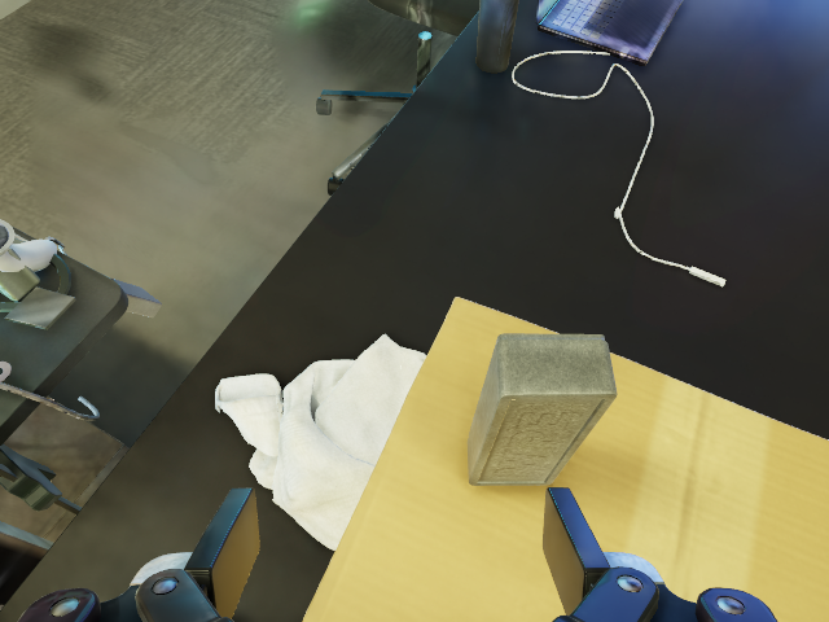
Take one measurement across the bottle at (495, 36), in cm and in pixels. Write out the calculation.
Actual size ≈ 5.5 cm
Edges: (478, 35), (512, 37)
Apparent size = √((512 - 478)² + (37 - 35)²) = 34 px
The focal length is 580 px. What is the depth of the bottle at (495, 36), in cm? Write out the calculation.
Distance = focal length · actual size / apparent size = 580 · 5.5 / 34 = 93.8 cm
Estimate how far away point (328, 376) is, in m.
0.65
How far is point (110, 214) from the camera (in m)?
1.73
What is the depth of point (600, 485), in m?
0.35
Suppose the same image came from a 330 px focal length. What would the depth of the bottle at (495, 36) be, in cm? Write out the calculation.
Distance = focal length · actual size / apparent size = 330 · 5.5 / 34 = 53.4 cm
